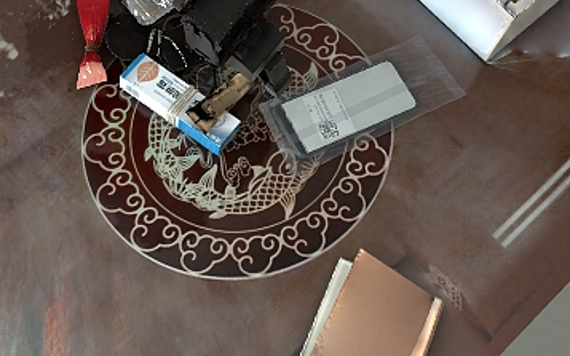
please estimate depth for the blue white ointment carton at x=181, y=94
Roughly is fine.
=> Around 1.2 metres.
The red packet at x=90, y=74 and the blue white ointment carton at x=181, y=94: distance? Roughly is fine.
=> I get 0.1 metres.
Please report the distance between the lens and the thick book at x=396, y=329. Roughly is fine.
=> Estimated at 1.1 metres.
